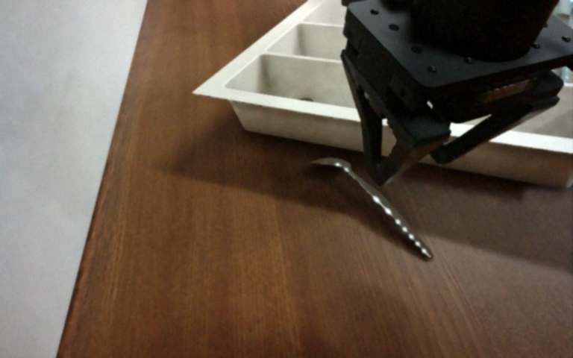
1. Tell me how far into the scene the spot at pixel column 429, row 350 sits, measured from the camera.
About 27.8 centimetres.
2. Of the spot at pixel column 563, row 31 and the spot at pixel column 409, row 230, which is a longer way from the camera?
The spot at pixel column 409, row 230.
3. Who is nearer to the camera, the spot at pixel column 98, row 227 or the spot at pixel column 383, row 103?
The spot at pixel column 383, row 103.
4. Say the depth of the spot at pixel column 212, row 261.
About 35.1 centimetres.
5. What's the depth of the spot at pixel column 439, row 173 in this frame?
About 40.1 centimetres.
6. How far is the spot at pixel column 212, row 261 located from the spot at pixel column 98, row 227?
About 10.7 centimetres.
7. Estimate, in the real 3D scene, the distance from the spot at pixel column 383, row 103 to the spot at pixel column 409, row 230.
About 13.5 centimetres.
